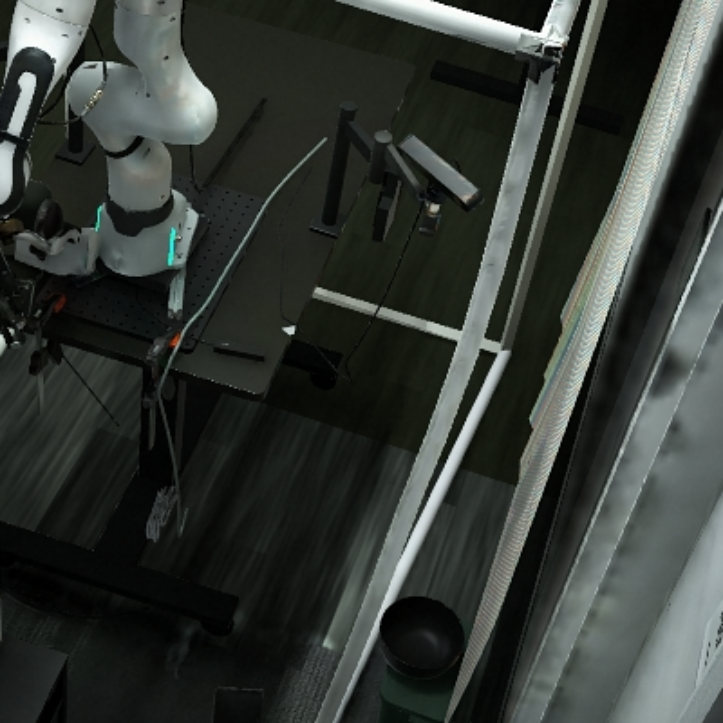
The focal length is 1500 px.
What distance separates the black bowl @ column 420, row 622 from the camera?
It's about 3.23m away.
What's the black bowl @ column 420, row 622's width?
Around 0.19m, I'd say.
